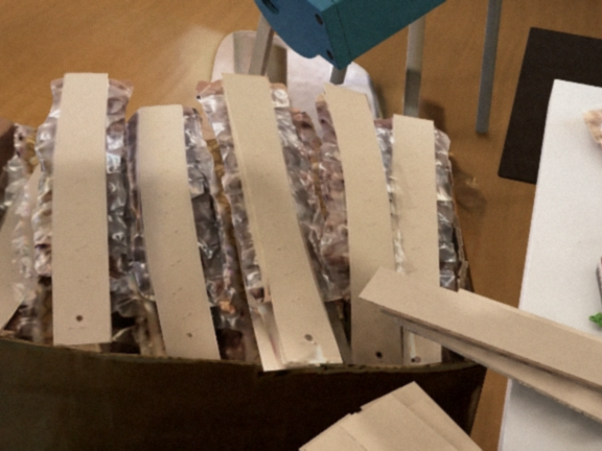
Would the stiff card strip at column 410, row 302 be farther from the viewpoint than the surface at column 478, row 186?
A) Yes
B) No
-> B
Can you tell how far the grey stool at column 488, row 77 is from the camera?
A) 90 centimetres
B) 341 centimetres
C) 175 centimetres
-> C
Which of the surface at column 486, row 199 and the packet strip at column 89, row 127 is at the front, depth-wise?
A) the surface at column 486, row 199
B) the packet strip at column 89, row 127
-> B
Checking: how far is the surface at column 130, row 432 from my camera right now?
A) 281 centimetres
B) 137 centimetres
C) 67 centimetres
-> C
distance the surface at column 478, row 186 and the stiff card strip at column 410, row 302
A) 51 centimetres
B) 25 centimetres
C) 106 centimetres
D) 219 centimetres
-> C
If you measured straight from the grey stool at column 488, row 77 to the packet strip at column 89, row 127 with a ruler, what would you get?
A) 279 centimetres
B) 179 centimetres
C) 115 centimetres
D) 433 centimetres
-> C
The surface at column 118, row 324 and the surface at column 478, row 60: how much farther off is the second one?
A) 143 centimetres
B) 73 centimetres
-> A
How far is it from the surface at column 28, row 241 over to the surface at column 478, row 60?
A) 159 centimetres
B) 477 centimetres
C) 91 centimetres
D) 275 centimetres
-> A
